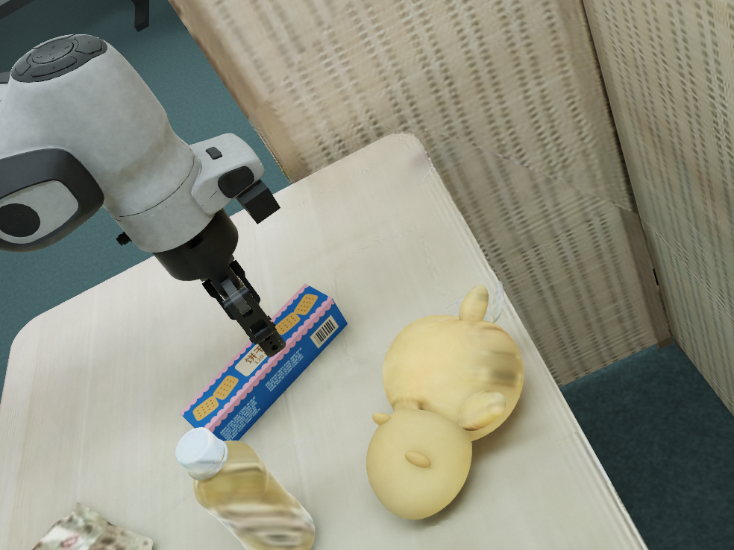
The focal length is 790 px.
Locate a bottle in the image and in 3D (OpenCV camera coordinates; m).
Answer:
(292, 531), at (-0.068, 0.237, 0.728)

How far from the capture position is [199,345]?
1033 mm

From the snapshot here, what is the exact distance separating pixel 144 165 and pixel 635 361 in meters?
1.280

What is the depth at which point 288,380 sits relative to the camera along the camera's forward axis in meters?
0.911

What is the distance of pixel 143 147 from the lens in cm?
60.6

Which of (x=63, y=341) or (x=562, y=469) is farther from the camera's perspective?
(x=63, y=341)

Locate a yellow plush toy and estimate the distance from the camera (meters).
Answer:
(430, 465), 0.673 meters

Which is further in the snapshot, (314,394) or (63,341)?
(63,341)

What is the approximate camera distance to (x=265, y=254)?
1.109m

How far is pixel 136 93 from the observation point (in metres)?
0.596

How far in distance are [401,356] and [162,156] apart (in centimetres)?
27.7

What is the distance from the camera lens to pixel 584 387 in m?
1.645

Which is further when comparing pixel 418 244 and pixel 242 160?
pixel 418 244

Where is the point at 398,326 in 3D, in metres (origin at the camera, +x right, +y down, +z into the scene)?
(0.036, 0.059, 0.910)

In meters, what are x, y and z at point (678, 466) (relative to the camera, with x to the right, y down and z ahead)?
(0.565, 0.348, 1.455)

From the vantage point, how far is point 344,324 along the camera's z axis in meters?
0.943

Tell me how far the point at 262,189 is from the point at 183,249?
8.5cm

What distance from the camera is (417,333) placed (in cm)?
73.5

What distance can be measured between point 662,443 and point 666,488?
9.3cm
